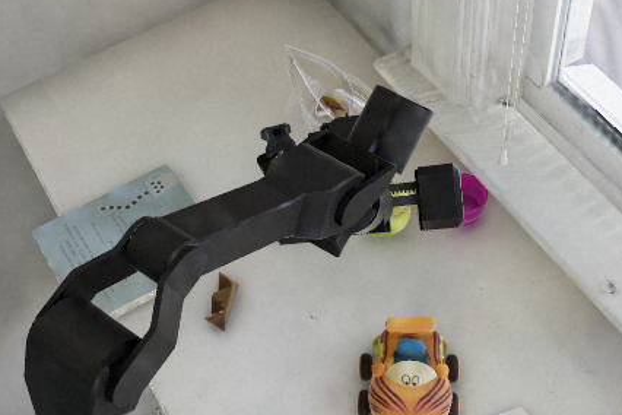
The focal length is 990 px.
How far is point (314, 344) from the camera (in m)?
1.05
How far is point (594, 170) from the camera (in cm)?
101.5
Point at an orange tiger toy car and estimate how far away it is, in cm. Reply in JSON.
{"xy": [409, 408], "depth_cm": 93.2}
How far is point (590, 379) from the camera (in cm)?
98.3
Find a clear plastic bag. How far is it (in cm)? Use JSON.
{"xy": [305, 103], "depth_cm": 112.6}
